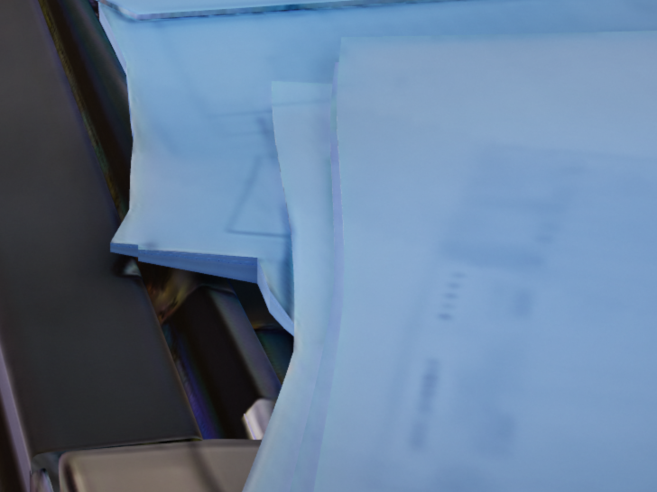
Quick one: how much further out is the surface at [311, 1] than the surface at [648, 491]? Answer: 28.9 centimeters
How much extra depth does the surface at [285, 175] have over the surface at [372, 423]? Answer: 13.7 centimeters
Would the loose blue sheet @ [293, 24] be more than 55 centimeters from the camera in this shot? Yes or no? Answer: Yes
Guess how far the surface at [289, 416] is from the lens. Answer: 66.0 centimeters
